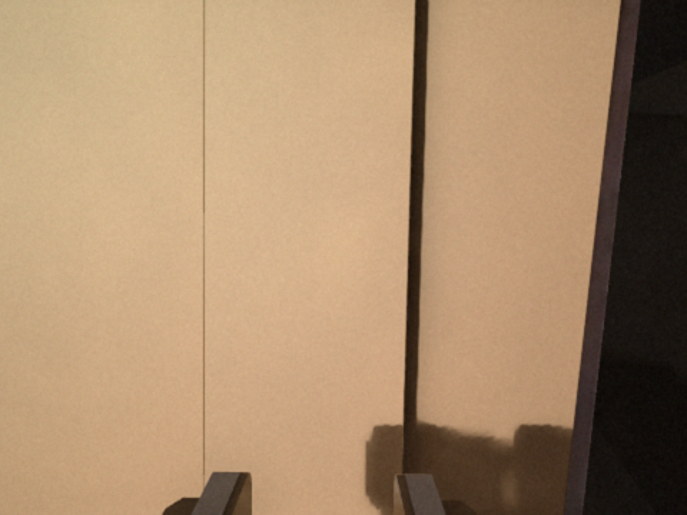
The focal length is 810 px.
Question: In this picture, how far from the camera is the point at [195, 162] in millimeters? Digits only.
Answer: 202

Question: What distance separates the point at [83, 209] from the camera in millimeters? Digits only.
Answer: 206

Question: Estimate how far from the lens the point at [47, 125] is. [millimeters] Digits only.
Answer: 204

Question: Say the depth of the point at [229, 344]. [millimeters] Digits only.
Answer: 206

